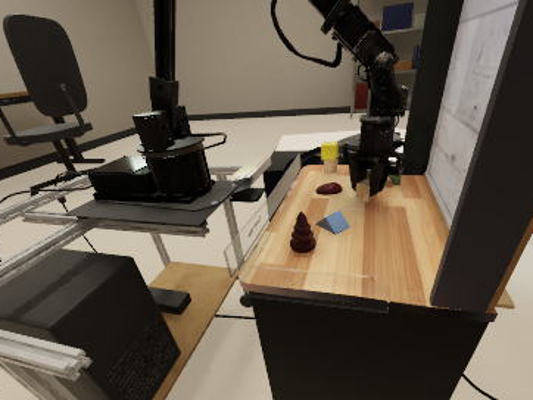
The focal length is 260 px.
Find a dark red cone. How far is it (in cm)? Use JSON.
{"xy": [304, 244], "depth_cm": 32.4}
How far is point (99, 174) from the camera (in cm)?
43.4
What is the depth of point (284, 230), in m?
0.38
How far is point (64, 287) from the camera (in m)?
0.42
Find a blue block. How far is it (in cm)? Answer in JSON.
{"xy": [329, 222], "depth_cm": 36.1}
